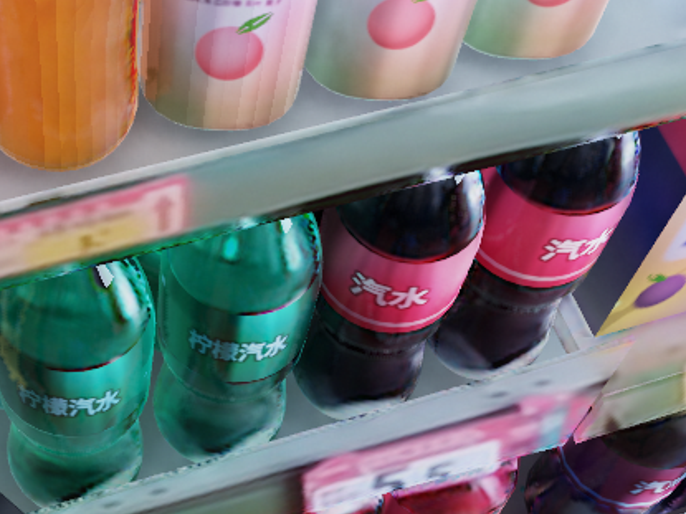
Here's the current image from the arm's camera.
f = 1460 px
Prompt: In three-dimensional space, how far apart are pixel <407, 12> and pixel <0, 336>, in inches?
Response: 10.9

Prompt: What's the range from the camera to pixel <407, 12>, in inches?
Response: 21.3

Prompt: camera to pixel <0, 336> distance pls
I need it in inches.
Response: 27.6

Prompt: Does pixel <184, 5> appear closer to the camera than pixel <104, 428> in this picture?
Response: yes

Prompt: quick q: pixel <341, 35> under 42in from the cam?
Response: yes

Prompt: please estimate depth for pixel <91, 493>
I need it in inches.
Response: 32.7

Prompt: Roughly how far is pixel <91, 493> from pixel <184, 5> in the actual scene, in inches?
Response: 15.9

